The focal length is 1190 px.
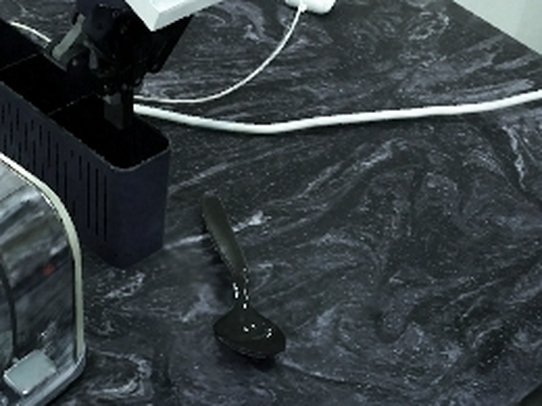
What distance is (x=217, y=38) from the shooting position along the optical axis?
1.281 m

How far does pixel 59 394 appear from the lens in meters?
0.895

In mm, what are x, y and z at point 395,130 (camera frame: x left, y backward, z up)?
(-125, -1196, 74)

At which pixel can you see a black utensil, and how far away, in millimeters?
[244,334], 959 millimeters

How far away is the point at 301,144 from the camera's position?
115.8cm

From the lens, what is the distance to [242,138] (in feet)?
3.788

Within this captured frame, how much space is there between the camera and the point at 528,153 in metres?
1.194

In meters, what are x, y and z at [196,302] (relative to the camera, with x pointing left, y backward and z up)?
(0.060, -0.982, -0.081)

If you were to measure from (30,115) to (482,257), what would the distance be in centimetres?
41.3

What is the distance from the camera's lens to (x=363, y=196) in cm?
111.0

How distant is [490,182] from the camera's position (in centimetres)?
115.1

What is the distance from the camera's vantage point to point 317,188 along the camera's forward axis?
111.1cm
